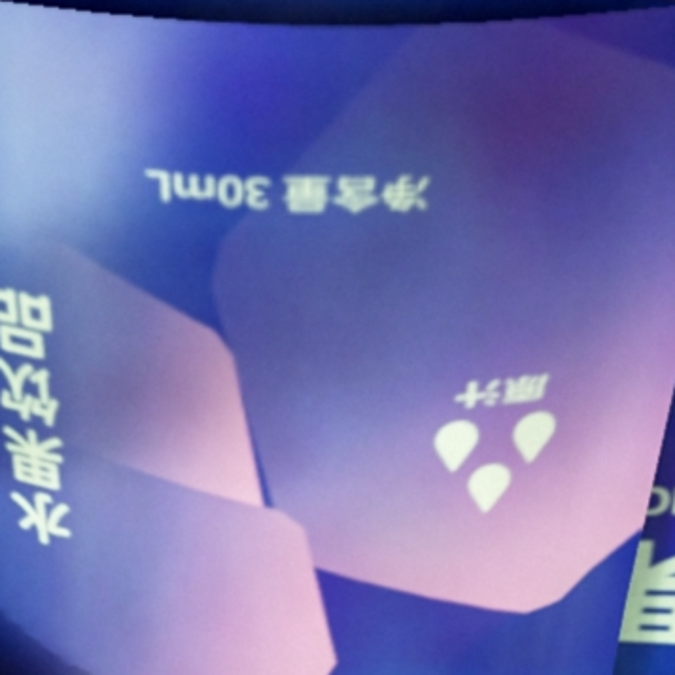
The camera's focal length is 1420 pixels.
Query: Report the depth value at the blue pouch near (188, 467).
Result: 11.7 cm
Query: Less than 5.6 cm between the lens and the surface at (373, 426)? True or false?
Result: false
Query: Say the depth of the surface at (148, 188).
Result: 10.2 cm
Query: What's the distance from my viewpoint to the surface at (199, 216)?
Result: 10.3 cm
Query: Taking depth into account, what's the distance between the surface at (199, 216) and the blue pouch near (188, 467)?
Result: 2.4 cm
